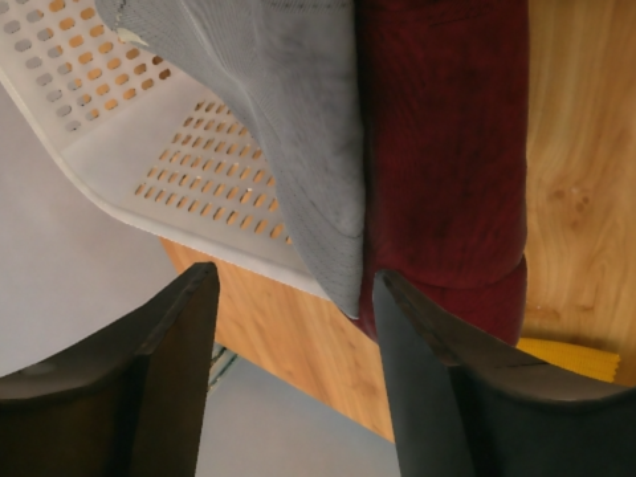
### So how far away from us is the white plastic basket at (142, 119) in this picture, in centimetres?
Close to 34.4 cm.

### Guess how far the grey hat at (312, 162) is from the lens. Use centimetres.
16.0 cm.

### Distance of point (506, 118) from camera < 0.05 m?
no

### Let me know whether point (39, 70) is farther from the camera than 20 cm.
yes

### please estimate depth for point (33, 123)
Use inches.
That's 12.1 in.

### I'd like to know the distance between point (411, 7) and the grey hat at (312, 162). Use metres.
I'd say 0.065 m.

